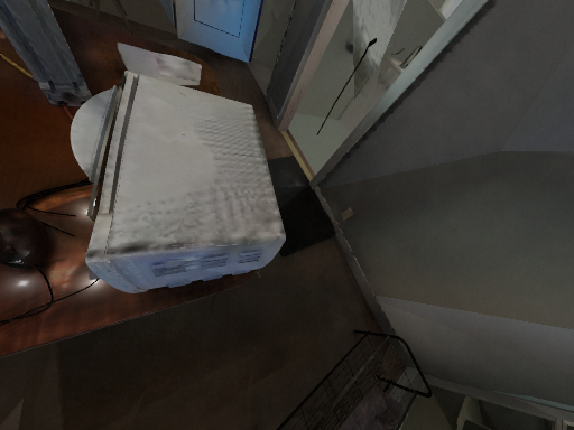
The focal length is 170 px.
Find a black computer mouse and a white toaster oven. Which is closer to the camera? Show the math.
Black computer mouse: at (20, 241), depth ≈ 26.8 cm
White toaster oven: at (157, 194), depth ≈ 22.6 cm
Compare the depths: 22.6 < 26.8
Closer: white toaster oven
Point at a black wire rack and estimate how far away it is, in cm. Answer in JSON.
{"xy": [372, 411], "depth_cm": 79.1}
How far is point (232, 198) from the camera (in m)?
0.270
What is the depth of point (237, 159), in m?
0.312
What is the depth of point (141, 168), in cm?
23.4
